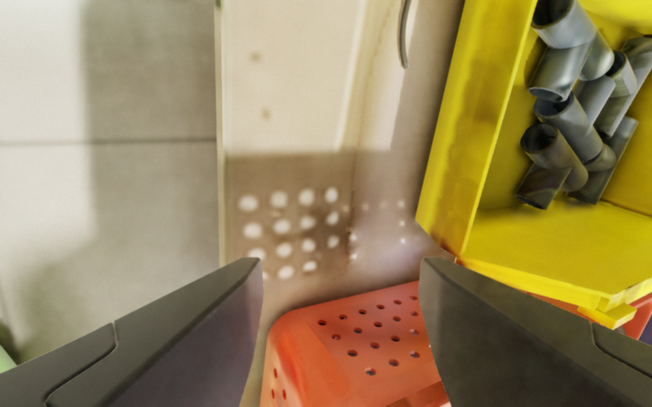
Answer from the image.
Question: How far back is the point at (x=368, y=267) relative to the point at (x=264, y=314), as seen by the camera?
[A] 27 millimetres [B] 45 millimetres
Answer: A

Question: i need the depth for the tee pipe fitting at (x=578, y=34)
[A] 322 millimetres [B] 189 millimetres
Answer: B

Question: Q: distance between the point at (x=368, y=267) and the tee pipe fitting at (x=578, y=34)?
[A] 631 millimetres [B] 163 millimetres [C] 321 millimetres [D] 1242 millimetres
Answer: B

